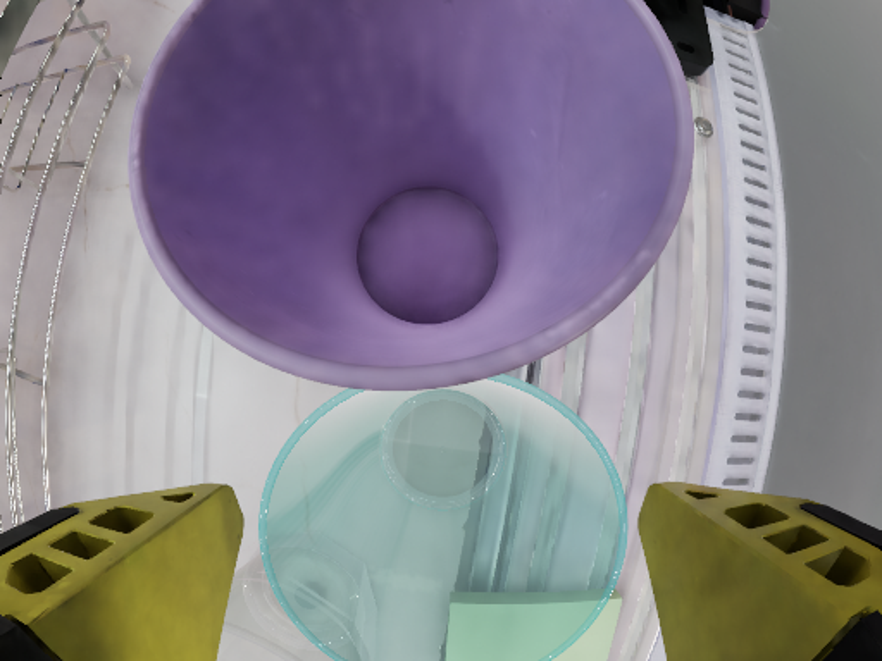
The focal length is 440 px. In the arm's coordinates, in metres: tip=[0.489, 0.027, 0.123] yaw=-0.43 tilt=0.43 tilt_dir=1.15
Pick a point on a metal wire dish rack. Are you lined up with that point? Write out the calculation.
Metal wire dish rack: pixel (33, 92)
Where the gripper would land: (442, 436)
Gap right in the image ≈ -0.158 m
Gap up in the image ≈ 0.131 m
Image right, in the arm's axes = (cos(yaw), sin(yaw)) = (cos(-0.43), sin(-0.43)) = (0.909, -0.417)
Image up, in the arm's axes = (-sin(yaw), cos(yaw)) = (0.417, 0.909)
Move = gap right * image right + gap up * image up = -0.158 * (0.909, -0.417) + 0.131 * (0.417, 0.909) = (-0.089, 0.185) m
New position = tip + move = (0.489, 0.027) + (-0.089, 0.185) = (0.400, 0.212) m
Length of the move = sqrt((-0.089)^2 + 0.185^2) = 0.205 m
Lined up (within 0.02 m)? 0.205 >= 0.02, so no
